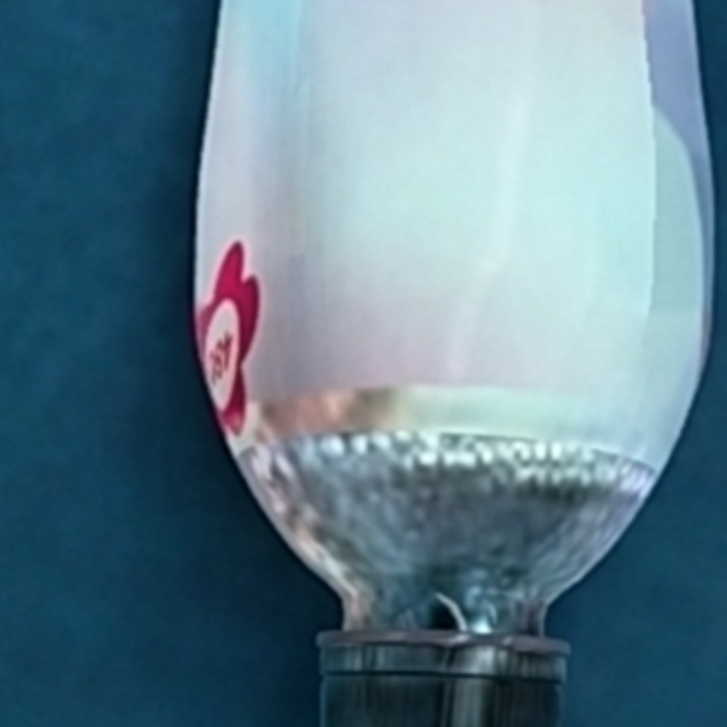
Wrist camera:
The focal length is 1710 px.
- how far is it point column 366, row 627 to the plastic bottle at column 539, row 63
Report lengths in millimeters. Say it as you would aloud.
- seventy-one millimetres
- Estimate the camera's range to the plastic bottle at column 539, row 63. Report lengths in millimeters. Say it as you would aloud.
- one hundred ninety-nine millimetres
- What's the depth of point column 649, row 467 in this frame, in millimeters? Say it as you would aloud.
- two hundred ten millimetres
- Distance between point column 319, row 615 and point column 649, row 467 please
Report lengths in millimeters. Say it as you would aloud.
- sixty-four millimetres
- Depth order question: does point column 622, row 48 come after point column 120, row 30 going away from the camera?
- no
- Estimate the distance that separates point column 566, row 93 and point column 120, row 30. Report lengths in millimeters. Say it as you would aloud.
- ninety-eight millimetres
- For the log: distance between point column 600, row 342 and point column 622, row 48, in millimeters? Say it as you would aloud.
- thirty-six millimetres
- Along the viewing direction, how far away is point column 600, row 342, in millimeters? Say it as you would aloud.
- one hundred ninety-seven millimetres
